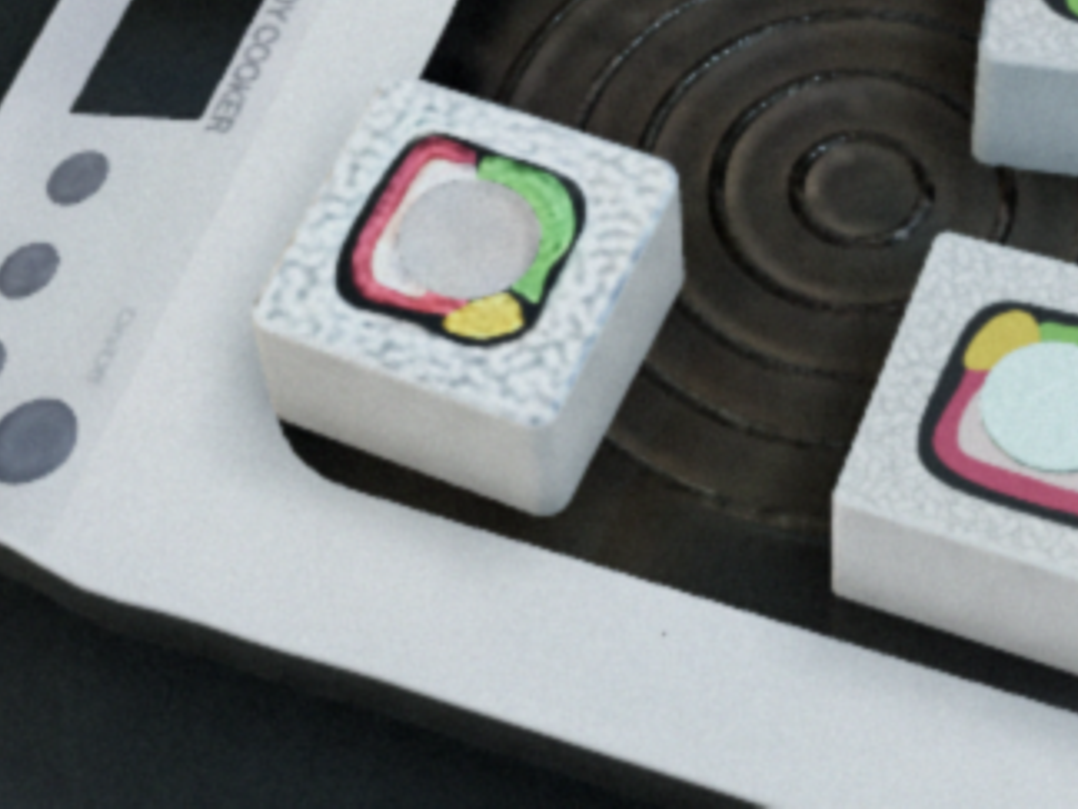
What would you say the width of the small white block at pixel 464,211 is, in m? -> The small white block at pixel 464,211 measures 0.042 meters across.
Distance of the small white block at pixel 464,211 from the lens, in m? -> The depth at the small white block at pixel 464,211 is 0.368 meters.
